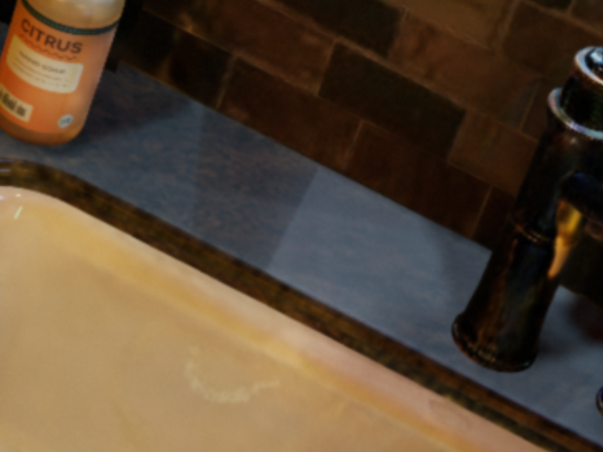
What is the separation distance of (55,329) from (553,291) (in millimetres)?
341

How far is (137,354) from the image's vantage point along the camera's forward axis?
8.220 ft

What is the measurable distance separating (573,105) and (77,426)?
436 millimetres

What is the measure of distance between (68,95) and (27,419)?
238 mm

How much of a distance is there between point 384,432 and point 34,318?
25.3cm

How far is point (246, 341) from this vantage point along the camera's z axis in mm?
2468

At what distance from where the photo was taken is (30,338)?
99.63 inches

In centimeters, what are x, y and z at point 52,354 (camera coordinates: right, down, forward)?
(-16.7, 8.6, 253.0)

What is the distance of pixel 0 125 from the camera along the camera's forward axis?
248.8 centimetres

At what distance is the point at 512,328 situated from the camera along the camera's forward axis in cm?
243.6

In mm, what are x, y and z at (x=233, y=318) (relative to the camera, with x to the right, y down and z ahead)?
(-45, 60, 2469)

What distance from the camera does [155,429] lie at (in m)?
2.526

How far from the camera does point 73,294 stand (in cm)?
250.3

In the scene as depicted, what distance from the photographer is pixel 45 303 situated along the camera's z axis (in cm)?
251.5
